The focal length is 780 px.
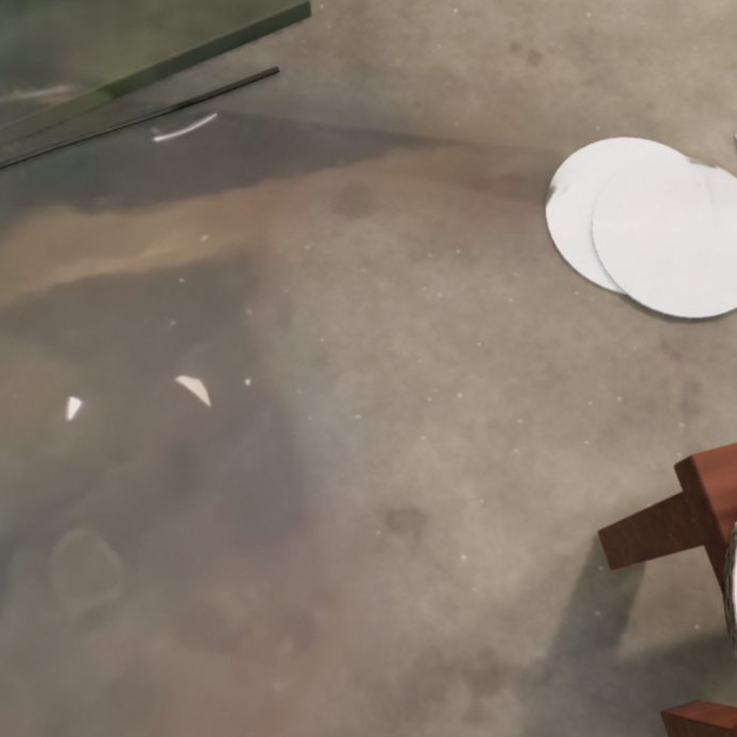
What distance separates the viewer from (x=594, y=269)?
2.820ft

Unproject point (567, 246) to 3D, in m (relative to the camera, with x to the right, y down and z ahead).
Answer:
(0.223, -0.136, 0.868)

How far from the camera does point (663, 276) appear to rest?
0.852m

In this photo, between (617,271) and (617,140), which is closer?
(617,271)

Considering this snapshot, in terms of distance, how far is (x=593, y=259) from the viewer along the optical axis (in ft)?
2.832

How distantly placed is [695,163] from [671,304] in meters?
0.186

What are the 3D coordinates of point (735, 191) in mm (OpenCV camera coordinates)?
(421, -203, 887)

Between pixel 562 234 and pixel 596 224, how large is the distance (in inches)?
1.57

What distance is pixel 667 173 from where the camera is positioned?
35.24 inches

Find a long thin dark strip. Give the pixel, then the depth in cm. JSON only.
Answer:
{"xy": [82, 136], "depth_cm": 91.1}

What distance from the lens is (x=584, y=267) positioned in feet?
2.822

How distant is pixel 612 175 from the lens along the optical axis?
89.8 cm

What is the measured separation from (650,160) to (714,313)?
7.81 inches

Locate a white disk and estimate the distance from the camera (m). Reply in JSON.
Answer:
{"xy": [712, 240], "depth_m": 0.867}

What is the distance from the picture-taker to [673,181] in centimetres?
89.2

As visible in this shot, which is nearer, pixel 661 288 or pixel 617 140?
pixel 661 288

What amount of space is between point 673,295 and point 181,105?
1.989 feet

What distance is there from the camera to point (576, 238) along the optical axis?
87.2 centimetres
